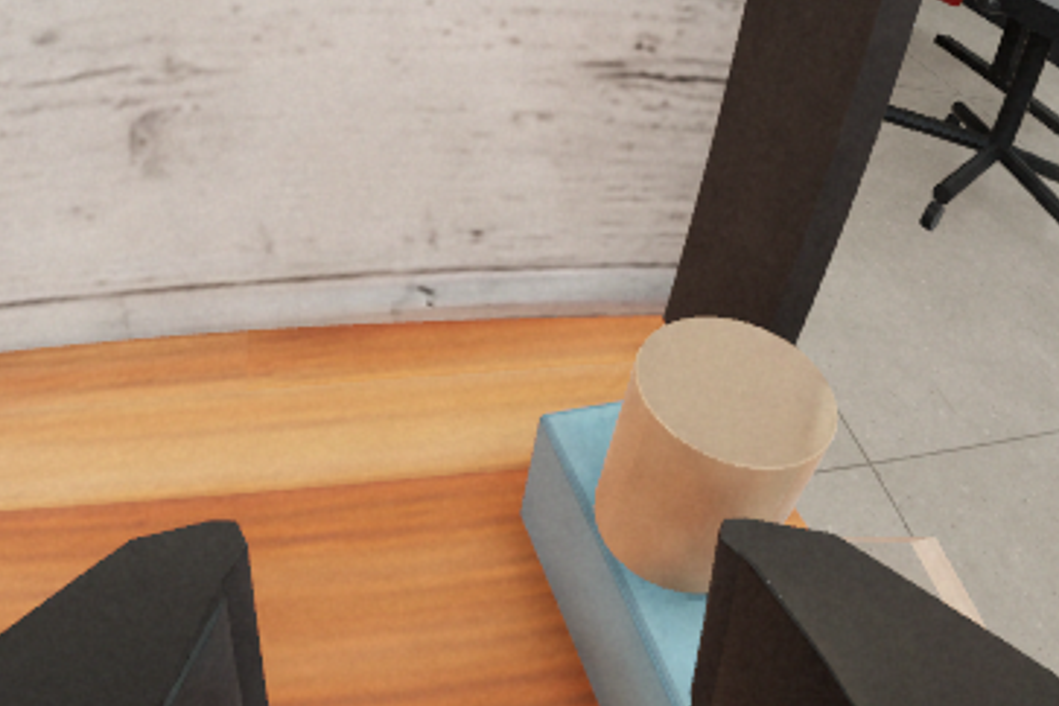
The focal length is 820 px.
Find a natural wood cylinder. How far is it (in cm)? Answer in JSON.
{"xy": [722, 430], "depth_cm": 9.8}
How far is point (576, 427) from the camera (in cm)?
13.8
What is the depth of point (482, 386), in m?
0.185
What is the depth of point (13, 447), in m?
0.164
